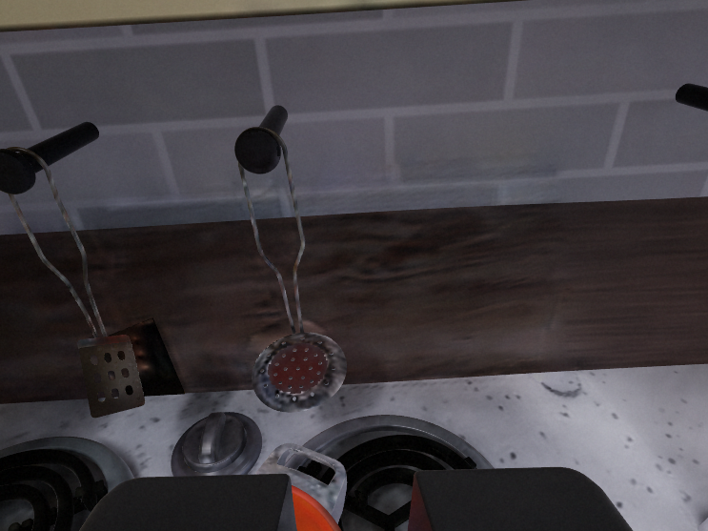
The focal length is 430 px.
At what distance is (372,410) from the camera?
0.285 meters

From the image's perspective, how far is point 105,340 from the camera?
0.210 metres

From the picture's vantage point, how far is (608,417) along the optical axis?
0.271m

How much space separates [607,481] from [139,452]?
0.905 feet

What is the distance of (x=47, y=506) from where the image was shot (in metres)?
0.222

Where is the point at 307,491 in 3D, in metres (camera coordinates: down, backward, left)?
(0.082, -0.154, 0.017)

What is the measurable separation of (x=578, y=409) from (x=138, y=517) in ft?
0.975

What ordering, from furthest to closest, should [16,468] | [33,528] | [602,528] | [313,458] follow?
1. [16,468]
2. [33,528]
3. [313,458]
4. [602,528]

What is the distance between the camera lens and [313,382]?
0.721 ft

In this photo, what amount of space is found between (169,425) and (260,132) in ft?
0.729

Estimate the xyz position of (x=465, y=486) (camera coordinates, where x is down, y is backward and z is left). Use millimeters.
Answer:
(23, -45, -12)

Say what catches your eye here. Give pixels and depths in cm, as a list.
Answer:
- slotted spatula (102, 410): 21.9 cm
- strainer (317, 399): 22.0 cm
- stove knob (206, 453): 24.3 cm

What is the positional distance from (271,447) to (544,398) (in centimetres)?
18.2

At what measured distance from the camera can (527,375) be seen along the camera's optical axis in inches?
12.00

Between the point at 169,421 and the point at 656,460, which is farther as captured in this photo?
the point at 169,421

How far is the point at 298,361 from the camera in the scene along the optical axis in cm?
21.6

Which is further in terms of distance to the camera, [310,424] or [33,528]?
[310,424]

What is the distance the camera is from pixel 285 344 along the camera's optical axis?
8.34 inches
